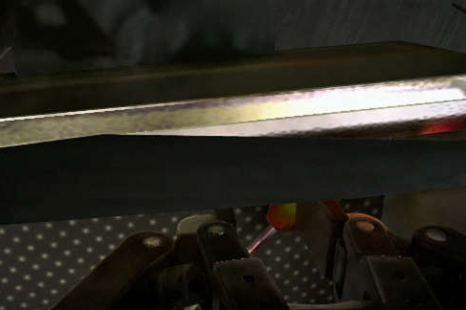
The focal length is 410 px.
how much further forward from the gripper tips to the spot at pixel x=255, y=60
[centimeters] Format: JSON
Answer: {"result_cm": 1.4}
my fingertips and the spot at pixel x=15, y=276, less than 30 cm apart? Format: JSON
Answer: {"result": true}
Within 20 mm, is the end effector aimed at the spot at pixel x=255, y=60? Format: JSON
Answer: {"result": false}
